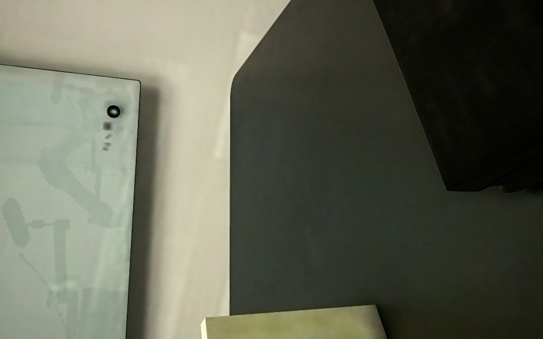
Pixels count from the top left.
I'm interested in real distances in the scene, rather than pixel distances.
Between the point at <6, 195> and the point at <378, 1>, the distance is seventy-four centimetres.
The real-world distance between the point at <254, 205> and the point at <264, 169> is approximately four centimetres.
The photo places the point at <6, 195> at a depth of seventy centimetres.
The depth of the point at <484, 238> is fourteen centimetres.
